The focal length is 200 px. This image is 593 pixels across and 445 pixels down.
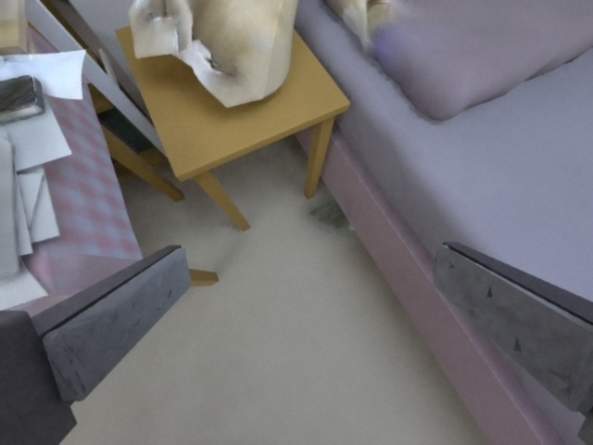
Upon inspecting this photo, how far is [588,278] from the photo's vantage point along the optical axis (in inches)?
15.46

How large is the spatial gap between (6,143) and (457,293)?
0.47 meters

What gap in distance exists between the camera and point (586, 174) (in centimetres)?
45.5

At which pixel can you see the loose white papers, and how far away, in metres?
[31,133], 0.271 metres

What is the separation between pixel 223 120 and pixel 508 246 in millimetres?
661

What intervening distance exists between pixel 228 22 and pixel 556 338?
21.90 inches

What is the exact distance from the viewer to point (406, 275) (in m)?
0.67

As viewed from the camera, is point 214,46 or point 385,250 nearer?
point 214,46

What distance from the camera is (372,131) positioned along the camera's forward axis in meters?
0.53

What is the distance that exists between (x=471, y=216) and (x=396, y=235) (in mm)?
208

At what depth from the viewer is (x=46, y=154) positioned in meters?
0.26

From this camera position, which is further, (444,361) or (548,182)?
(444,361)

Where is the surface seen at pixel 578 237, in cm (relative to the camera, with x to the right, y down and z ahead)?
(58.0, 3.1, 41.6)

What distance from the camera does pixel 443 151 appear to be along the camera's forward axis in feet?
1.51

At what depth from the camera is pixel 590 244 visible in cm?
41.1

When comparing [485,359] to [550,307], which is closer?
[550,307]

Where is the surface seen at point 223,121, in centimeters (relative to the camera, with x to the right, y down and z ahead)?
(-16.8, -23.2, 46.6)

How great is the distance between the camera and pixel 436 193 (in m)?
0.45
